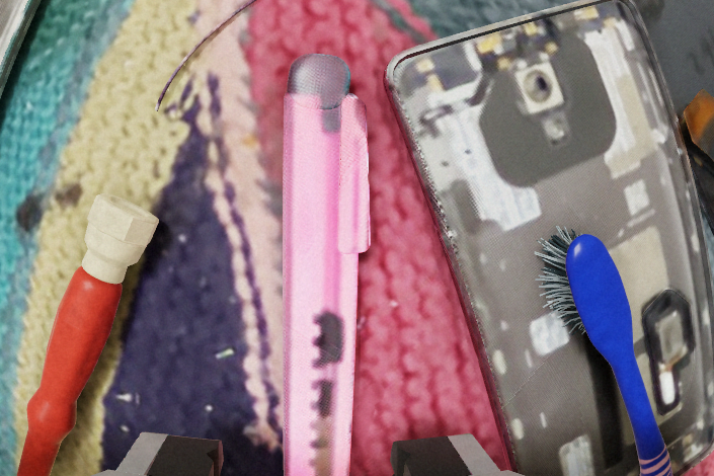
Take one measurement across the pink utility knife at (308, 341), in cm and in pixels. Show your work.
True size ≈ 1.6 cm
Edge pixels: (282, 341), (355, 341)
Apparent size = 355 - 282 = 73 px
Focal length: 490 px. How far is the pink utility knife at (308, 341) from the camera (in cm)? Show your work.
Depth = focal length · true size / apparent size = 490 · 1.6 / 73 = 10.7 cm
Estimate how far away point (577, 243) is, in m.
0.09
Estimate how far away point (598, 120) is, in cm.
11.0
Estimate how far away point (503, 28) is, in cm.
10.9
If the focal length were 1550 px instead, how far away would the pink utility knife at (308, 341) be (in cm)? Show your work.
Depth = focal length · true size / apparent size = 1550 · 1.6 / 73 = 34.0 cm
